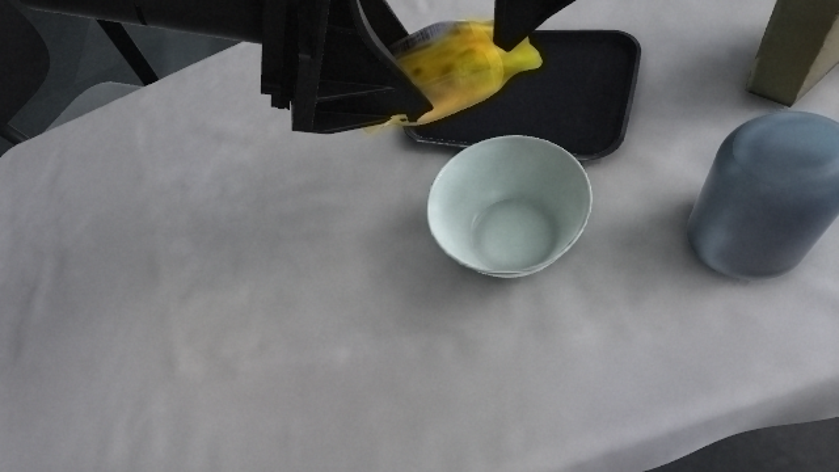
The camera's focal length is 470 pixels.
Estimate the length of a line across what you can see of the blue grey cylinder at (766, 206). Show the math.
Real span ≈ 11.0 cm
Opposite edges: (737, 277), (808, 111)
Span in pixels = √((808 − 737)² + (277 − 111)²) = 181 px
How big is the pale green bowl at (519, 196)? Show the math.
Real span ≈ 11.5 cm
Opposite edges: (453, 260), (564, 149)
Span in pixels = √((564 − 453)² + (260 − 149)²) = 157 px
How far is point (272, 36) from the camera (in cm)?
23.1
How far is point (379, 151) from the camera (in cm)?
47.8
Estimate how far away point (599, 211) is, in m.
0.38
